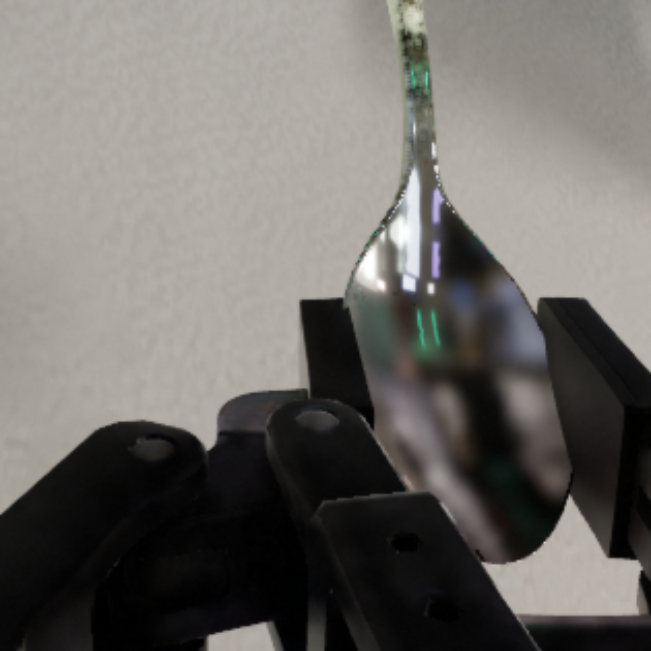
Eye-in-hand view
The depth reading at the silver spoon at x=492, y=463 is 6.3 inches.
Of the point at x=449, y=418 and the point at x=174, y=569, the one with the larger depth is the point at x=449, y=418.
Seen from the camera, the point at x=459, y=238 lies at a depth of 6.8 inches.
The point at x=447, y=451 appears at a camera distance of 6.3 inches.
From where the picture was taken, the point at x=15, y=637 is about 3.5 inches away.
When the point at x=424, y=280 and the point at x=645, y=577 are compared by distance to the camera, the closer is the point at x=645, y=577.
